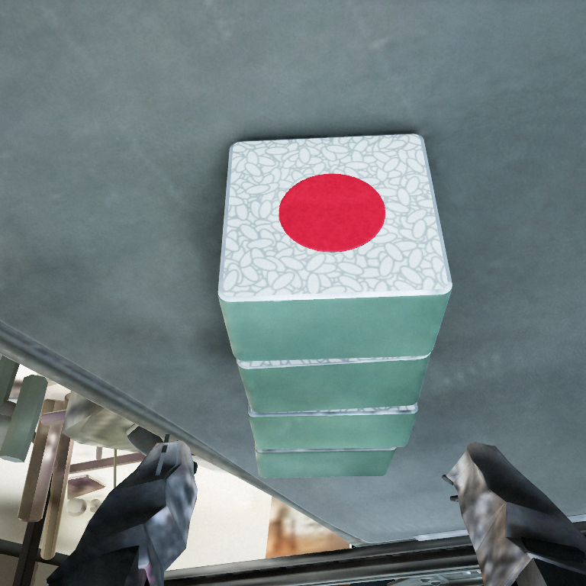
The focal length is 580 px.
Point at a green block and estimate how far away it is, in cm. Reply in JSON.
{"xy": [361, 289], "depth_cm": 8.9}
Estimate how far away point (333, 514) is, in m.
0.34
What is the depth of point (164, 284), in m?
0.15
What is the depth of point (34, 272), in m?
0.14
